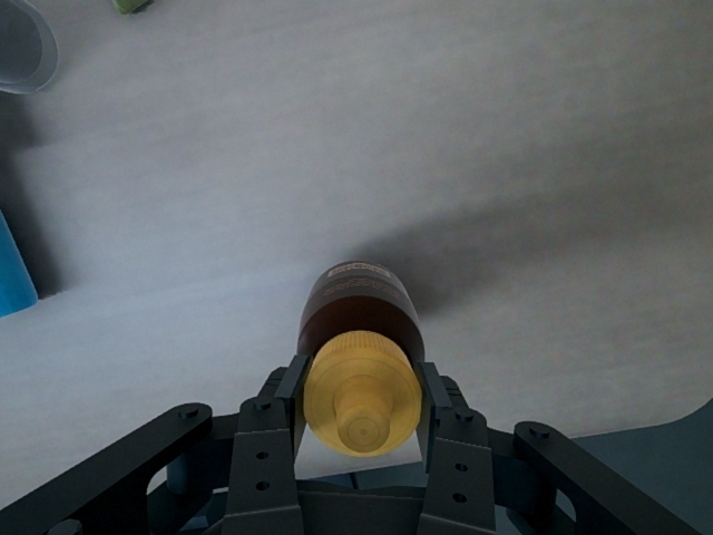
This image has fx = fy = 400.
<question>What's the camera depth reading for point (510, 260)? Use cm. A rough figure will do. Reply in plain English.</question>
<answer>It's roughly 25 cm from the lens.</answer>
<question>What's the camera depth reading for point (602, 134)? Use cm. A rough figure will do. Reply in plain English.</question>
<answer>It's roughly 23 cm from the lens.</answer>
<question>What's the camera depth reading for point (507, 211)? Use cm. A rough figure will do. Reply in plain English.</question>
<answer>It's roughly 24 cm from the lens.</answer>
<question>What's the camera depth reading for point (154, 156)? Use cm. A rough figure will do. Reply in plain English.</question>
<answer>It's roughly 24 cm from the lens.</answer>
<question>What's the camera depth reading for point (50, 230)? Use cm. A rough figure will do. Reply in plain English.</question>
<answer>It's roughly 25 cm from the lens.</answer>
<question>What's the camera depth reading for point (97, 173)? Use cm. A rough figure will do. Reply in plain English.</question>
<answer>It's roughly 24 cm from the lens.</answer>
<question>the camera and point (178, 158) more than 40 cm apart?</question>
<answer>Nope.</answer>
<question>What is the Euclidean distance between point (97, 173) and point (510, 260)? Use cm. A rough figure will do. Reply in plain English.</question>
<answer>Around 26 cm, point to point.</answer>
